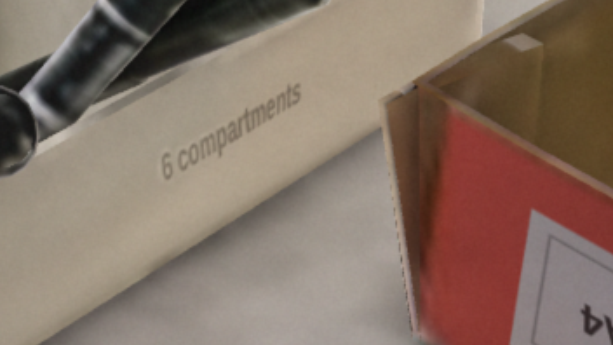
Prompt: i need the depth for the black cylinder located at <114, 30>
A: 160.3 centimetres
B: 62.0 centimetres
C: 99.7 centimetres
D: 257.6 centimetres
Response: B

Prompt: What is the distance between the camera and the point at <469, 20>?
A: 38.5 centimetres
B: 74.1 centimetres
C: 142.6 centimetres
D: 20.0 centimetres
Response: B

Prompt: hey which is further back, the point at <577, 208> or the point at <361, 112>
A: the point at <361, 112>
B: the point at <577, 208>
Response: A

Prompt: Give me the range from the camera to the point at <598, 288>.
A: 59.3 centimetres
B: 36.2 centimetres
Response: A

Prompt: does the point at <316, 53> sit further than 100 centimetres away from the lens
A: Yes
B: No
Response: B

